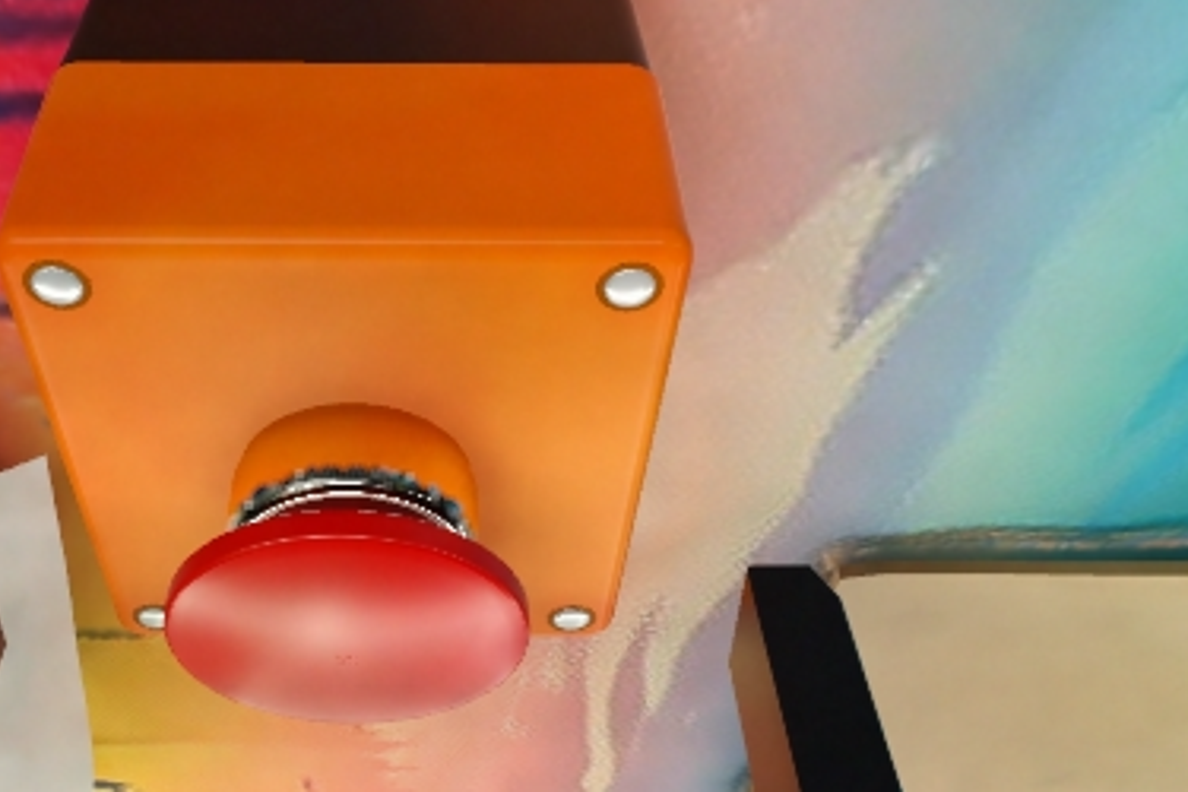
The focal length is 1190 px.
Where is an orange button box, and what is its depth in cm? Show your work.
Position in the image: (394, 419)
Endpoints: (19, 331), (677, 331)
Span in the image = 677 - 19 = 658 px
True span ≈ 7.0 cm
Depth = focal length * true span / span in the image = 1190 * 7.0 / 658 = 12.7 cm
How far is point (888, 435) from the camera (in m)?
0.236
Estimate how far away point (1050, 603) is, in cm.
26.6
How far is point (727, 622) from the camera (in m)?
0.288
